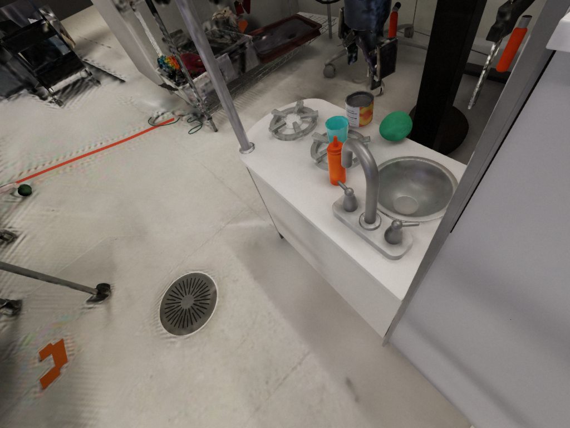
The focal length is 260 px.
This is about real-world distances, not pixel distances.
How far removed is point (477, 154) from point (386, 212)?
34.4cm

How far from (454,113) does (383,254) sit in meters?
1.04

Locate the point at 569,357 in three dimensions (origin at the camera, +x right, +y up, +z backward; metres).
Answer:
(0.236, -0.119, -0.212)

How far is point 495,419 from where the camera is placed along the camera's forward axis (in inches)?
17.16

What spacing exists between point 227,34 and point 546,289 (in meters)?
2.05

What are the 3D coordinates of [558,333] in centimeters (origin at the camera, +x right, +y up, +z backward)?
(22.0, -9.6, -20.5)

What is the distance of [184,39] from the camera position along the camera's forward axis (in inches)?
68.20

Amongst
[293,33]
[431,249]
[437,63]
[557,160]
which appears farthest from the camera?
[293,33]

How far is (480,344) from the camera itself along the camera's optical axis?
315 mm

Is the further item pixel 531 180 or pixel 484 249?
pixel 484 249

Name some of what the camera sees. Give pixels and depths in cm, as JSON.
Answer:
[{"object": "grey faucet", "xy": [369, 159], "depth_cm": 36.2}, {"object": "faucet handle", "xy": [394, 236], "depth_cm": 41.5}, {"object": "tin can", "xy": [361, 118], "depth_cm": 61.6}, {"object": "green ball", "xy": [389, 129], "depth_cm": 54.8}]

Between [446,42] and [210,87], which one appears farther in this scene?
[210,87]

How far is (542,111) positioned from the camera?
12.4 cm

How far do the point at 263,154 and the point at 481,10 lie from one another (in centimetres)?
54.4

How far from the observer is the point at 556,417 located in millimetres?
284

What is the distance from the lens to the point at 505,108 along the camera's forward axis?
12.5 centimetres

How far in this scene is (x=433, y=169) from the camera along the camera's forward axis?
0.53 m

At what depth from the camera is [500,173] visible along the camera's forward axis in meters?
0.16
